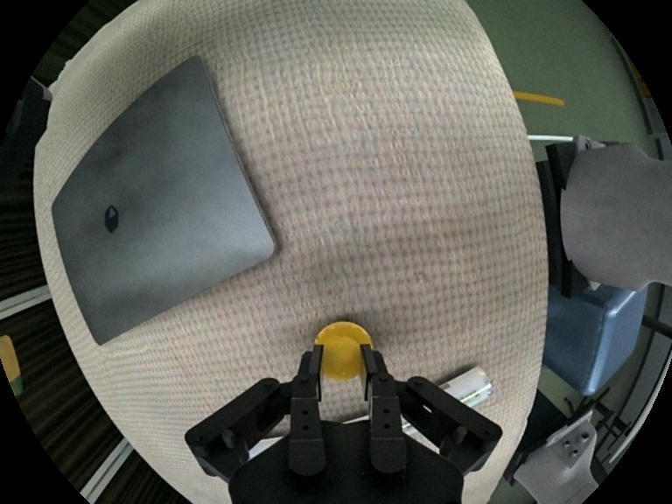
Is point (230, 66) more than 30 centimeters from where the picture was taken? Format: JSON
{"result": false}

Is the small yellow toy at (340, 369) more than 19 centimeters from where the picture was taken? Format: JSON
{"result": false}

Is point (388, 158) more than 7 centimeters from where the picture was taken? Format: JSON
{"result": true}

